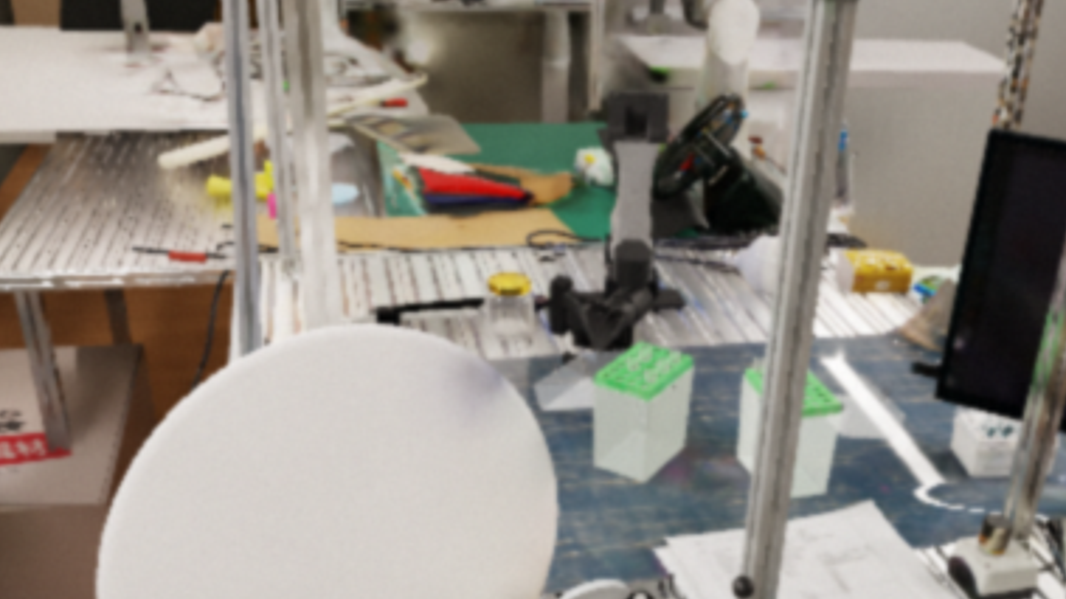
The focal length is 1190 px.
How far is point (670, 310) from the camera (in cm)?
207.0
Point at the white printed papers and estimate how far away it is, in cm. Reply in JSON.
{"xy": [842, 580], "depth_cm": 139.8}
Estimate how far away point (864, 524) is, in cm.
149.3
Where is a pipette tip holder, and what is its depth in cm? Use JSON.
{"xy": [637, 448], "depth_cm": 154.6}
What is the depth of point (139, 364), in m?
2.73
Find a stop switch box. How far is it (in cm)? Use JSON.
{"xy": [994, 563], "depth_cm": 136.8}
